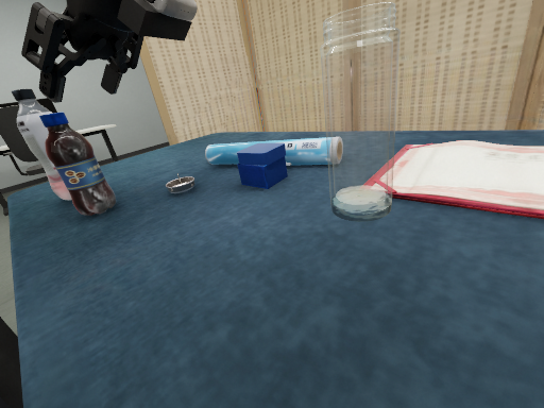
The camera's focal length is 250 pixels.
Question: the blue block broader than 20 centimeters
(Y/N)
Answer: N

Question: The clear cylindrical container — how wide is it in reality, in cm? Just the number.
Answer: 6.5

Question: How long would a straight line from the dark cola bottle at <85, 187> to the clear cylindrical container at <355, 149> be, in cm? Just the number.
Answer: 40.3

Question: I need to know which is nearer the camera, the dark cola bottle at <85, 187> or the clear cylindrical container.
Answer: clear cylindrical container

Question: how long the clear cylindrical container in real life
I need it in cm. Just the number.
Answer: 18.6

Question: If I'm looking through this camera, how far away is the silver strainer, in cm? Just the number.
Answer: 44.8

